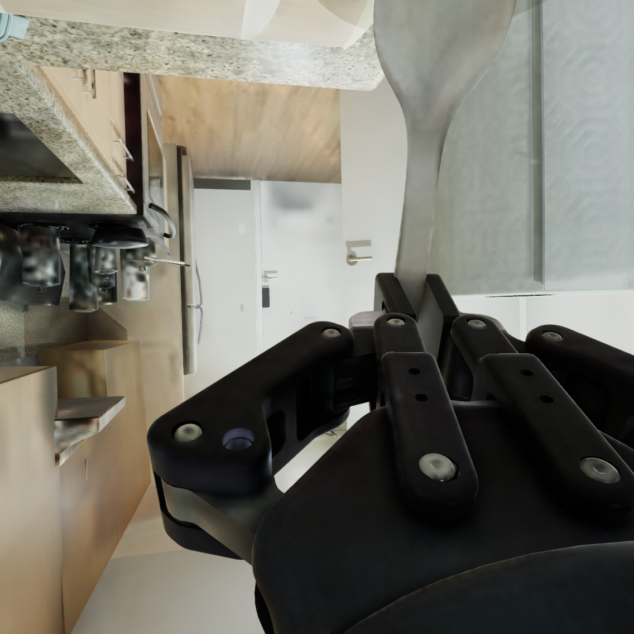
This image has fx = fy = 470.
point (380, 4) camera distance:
12.6 centimeters
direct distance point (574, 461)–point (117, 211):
192.2 centimeters
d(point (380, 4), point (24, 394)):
164.6 centimeters
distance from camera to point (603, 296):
179.4 centimeters
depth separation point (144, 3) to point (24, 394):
87.9 centimeters
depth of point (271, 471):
8.8 centimeters
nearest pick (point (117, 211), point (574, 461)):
point (574, 461)
